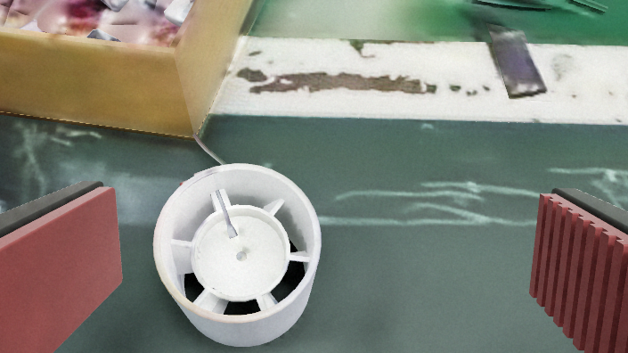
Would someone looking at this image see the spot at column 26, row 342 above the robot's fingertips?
No
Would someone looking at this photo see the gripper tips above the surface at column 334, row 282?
Yes
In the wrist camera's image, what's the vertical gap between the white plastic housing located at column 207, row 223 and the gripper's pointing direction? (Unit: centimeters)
Down by 2.1cm
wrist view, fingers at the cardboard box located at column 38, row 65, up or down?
Up
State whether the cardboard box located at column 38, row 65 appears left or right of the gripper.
Left
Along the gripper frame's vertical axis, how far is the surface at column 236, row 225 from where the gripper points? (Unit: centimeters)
Down by 2.4cm
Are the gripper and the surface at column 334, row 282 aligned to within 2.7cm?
No
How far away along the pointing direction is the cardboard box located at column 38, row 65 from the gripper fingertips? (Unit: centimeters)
9.7cm
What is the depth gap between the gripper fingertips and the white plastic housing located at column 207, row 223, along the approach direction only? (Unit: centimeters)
6.5cm
